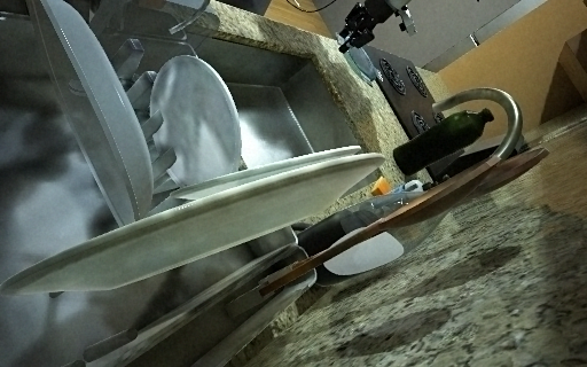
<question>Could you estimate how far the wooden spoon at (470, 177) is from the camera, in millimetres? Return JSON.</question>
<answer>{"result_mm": 278}</answer>
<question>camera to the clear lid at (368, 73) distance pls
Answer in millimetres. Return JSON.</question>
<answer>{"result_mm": 1148}</answer>
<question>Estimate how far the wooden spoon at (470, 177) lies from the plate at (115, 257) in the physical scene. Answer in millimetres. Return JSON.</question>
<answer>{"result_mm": 230}</answer>
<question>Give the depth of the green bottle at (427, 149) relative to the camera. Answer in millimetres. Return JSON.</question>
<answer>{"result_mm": 1121}</answer>
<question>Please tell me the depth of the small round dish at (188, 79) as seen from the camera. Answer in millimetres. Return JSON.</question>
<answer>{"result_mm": 348}</answer>
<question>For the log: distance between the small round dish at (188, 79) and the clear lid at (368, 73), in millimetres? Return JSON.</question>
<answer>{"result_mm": 887}</answer>
